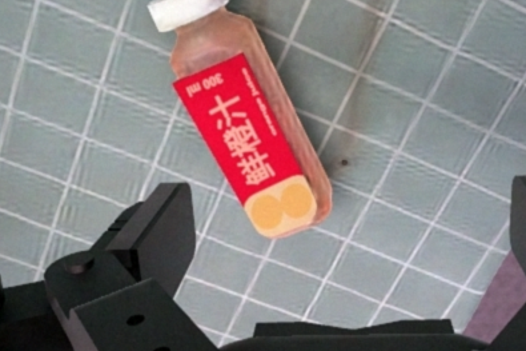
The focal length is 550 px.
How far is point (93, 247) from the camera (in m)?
0.117
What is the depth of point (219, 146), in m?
0.306
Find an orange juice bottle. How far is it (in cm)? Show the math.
Location: (244, 103)
Edges: (207, 145), (291, 105)
Apparent span = √((291 - 207)² + (145 - 105)²) = 93 px
True span ≈ 5.4 cm
Distance from the camera = focal length × true span / apparent span = 550 × 5.4 / 93 = 31.9 cm
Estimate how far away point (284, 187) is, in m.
0.317
